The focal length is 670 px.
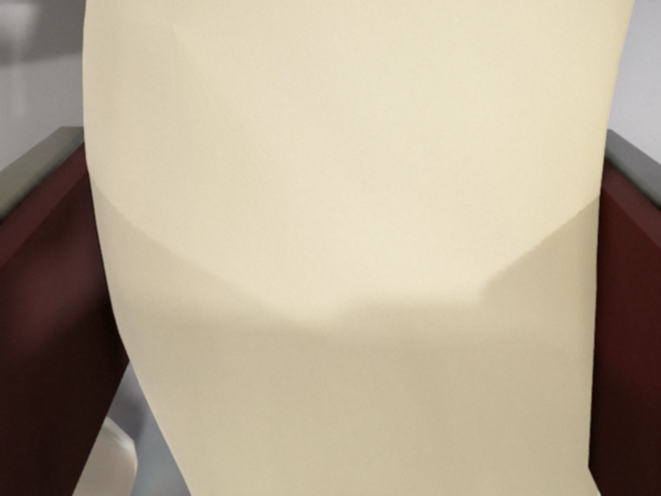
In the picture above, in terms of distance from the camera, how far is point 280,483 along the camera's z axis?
61mm

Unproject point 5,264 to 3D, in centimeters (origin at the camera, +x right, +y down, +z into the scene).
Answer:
(-2.2, 0.1, 4.5)

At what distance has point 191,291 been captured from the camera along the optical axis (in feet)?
0.184

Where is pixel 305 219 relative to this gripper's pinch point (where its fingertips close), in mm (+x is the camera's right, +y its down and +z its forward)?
(-2, -1, -23)

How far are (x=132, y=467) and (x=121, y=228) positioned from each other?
74mm

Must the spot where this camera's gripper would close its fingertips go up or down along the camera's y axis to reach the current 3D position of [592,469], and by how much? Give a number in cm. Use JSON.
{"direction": "down", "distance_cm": 2.1}

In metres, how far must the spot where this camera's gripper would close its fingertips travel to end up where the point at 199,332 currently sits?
0.023

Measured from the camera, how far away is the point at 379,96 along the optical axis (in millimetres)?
50

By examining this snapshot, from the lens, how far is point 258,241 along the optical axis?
0.052 metres

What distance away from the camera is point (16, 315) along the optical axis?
0.047 m

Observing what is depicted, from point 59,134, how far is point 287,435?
3.7cm

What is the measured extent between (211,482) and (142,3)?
0.045 meters

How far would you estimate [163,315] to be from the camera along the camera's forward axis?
5.9 cm

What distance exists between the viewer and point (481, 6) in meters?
0.051

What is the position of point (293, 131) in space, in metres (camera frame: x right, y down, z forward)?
(-0.003, -0.009, 0.050)

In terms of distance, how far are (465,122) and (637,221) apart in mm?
15

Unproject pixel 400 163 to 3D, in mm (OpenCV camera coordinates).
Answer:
(5, -6, 52)

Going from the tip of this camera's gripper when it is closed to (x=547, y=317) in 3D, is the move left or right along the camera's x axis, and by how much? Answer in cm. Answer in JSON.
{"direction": "right", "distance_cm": 1.8}

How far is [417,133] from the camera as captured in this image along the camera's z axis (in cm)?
5.1

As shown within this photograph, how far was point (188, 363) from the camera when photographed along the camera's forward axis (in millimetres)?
60
